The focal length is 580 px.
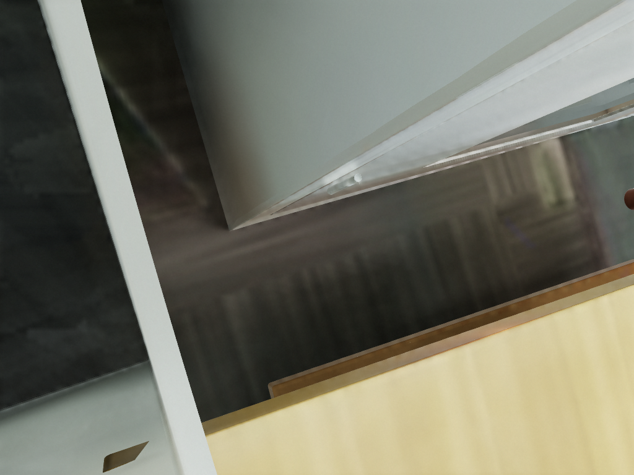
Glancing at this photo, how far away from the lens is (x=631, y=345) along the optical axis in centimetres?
31.6

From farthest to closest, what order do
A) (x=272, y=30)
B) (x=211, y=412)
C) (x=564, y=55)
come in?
(x=211, y=412) > (x=272, y=30) > (x=564, y=55)

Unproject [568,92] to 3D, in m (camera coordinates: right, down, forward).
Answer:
(0.117, -0.068, 0.273)

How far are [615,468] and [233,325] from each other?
0.382 m

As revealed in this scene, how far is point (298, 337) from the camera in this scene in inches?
24.38

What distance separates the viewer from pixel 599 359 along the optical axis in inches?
12.13

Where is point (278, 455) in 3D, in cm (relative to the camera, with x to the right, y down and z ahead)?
(-1.6, 9.4, 25.2)

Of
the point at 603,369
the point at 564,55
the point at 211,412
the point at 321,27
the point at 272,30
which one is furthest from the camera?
the point at 211,412

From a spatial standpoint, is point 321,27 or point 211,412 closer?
point 321,27

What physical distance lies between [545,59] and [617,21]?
24 millimetres

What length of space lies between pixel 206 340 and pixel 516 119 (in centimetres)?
38.5

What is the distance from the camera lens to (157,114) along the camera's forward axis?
1.951 feet

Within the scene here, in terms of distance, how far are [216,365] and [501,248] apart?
0.364m

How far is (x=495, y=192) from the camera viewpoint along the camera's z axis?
28.00 inches

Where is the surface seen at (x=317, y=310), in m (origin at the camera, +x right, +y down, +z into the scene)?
(0.001, 0.078, 0.628)

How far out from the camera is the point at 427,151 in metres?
0.362

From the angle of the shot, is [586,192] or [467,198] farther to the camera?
[586,192]

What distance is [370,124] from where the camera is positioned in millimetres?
254

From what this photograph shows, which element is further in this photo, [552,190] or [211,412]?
[552,190]

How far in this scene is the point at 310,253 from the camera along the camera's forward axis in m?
0.632

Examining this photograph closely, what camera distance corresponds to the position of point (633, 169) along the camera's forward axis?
0.782 meters

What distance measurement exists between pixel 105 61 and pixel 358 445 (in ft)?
1.567

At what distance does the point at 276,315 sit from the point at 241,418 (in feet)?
1.175
